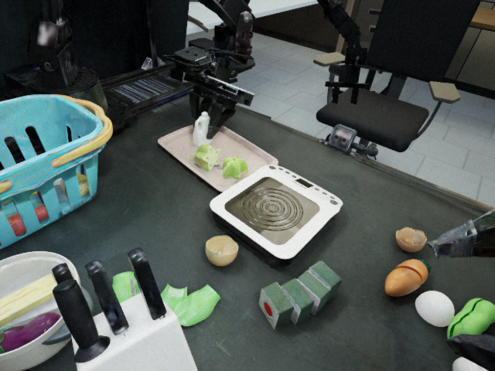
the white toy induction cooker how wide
0.155 m.
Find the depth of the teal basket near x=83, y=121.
0.477 m.
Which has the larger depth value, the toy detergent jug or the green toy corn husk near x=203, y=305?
The toy detergent jug.
